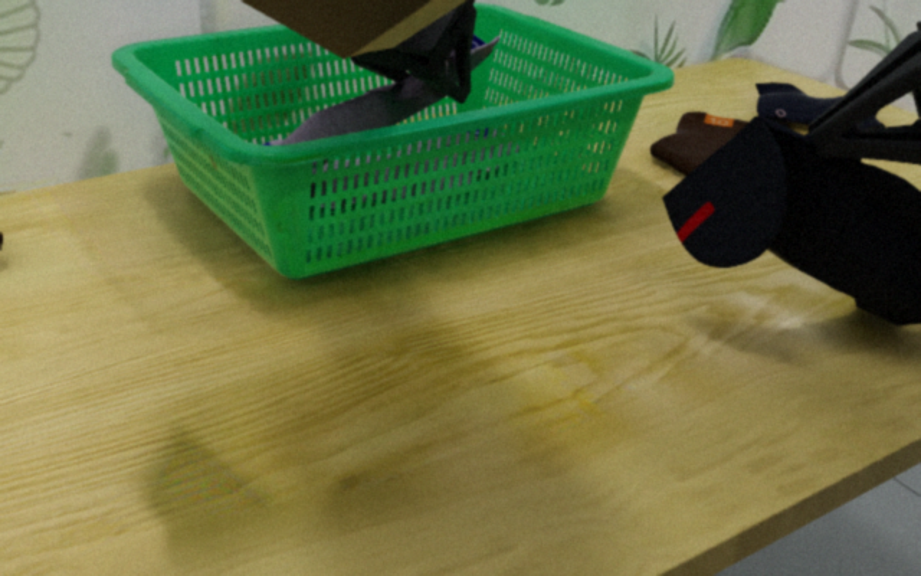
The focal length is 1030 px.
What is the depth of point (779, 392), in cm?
59.0
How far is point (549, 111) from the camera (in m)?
0.697
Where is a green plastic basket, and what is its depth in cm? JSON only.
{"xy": [228, 163], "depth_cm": 67.1}
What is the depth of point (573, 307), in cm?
67.3
